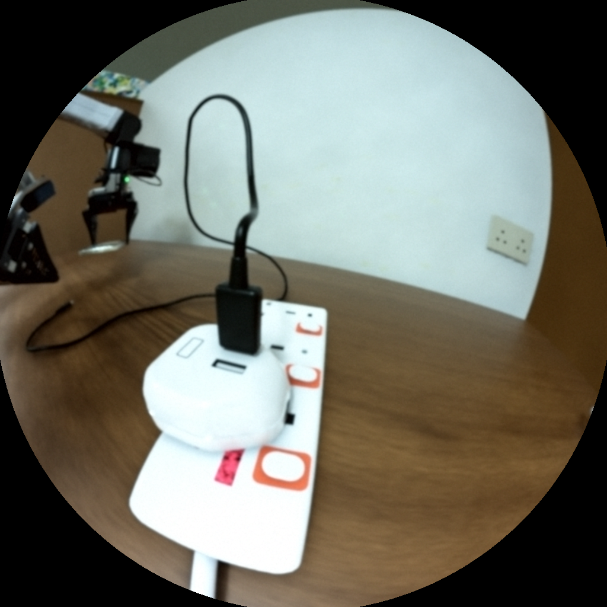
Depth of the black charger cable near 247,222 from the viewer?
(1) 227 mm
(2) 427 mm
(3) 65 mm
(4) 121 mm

3

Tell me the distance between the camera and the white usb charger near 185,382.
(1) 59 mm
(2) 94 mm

1

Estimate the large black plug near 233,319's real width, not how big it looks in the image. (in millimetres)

17 mm

